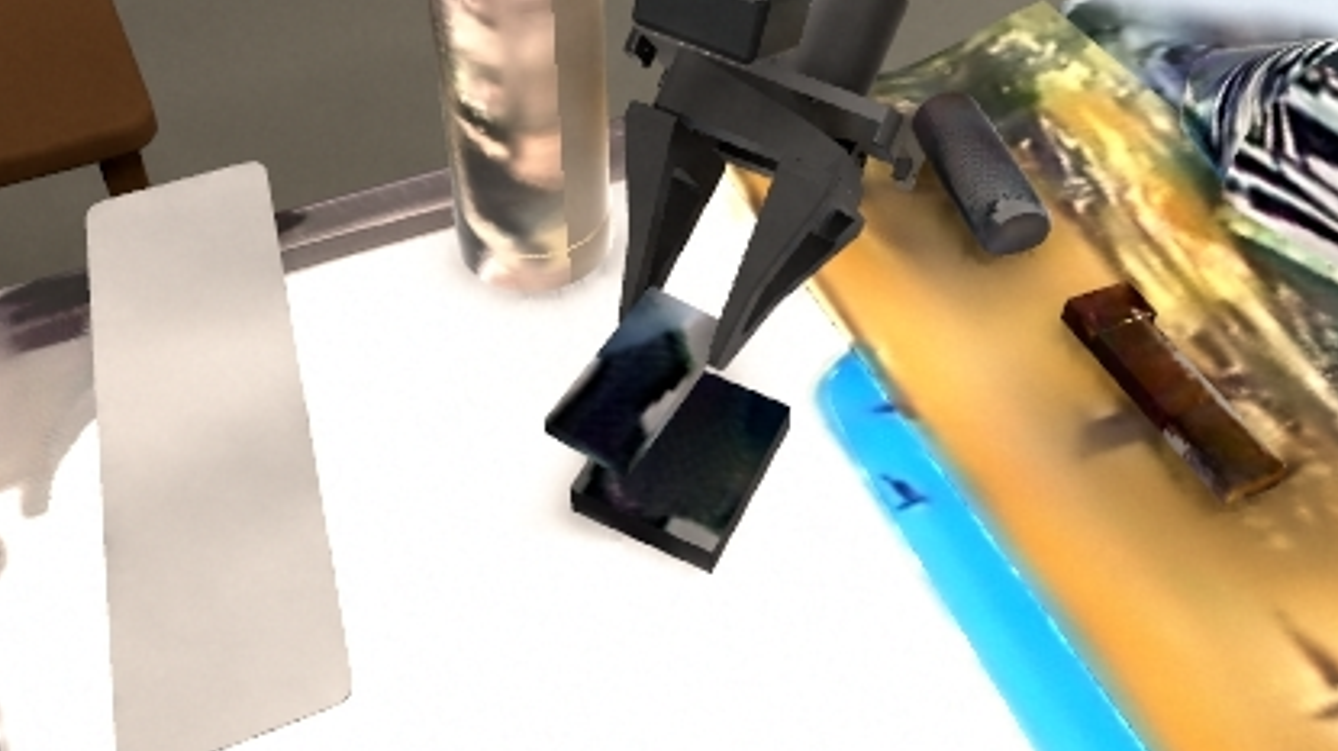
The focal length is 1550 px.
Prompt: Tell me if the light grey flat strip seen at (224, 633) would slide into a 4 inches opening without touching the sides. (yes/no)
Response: yes

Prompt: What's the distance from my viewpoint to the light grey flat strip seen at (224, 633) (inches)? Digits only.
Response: 20.8

